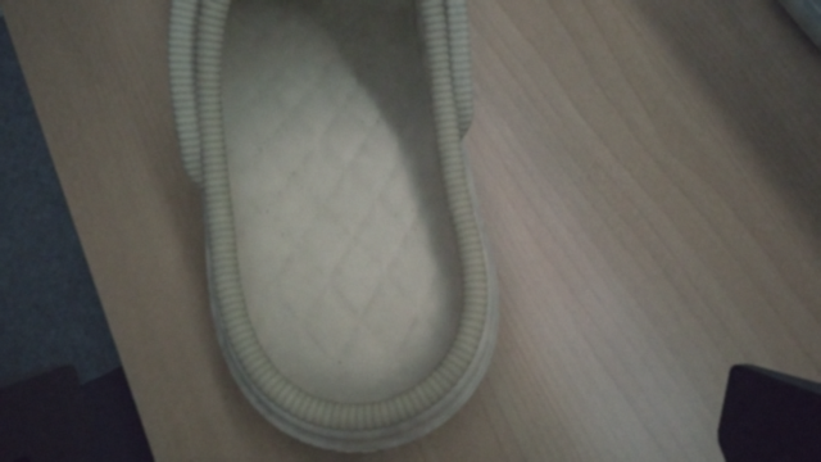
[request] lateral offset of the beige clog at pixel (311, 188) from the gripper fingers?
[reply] 32 mm to the left.
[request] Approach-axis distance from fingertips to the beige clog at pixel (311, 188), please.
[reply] About 121 mm along the axis.
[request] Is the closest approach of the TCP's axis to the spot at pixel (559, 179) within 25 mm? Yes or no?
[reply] no
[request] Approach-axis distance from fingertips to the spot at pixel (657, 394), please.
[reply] Roughly 104 mm.
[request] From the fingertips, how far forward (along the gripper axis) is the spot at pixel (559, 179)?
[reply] About 157 mm along the axis.
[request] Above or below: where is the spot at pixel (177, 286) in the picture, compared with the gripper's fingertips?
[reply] The spot at pixel (177, 286) appears above the gripper's fingertips in the picture.
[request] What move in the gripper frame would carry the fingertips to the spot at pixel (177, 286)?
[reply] It's 85 mm to the left, 43 mm down and 132 mm forward.
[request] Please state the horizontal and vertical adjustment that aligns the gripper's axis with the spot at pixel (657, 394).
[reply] The alignment correction needed for the spot at pixel (657, 394) in the gripper frame is 86 mm to the right and 71 mm down.
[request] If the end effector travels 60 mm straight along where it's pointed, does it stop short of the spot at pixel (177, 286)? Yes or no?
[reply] yes
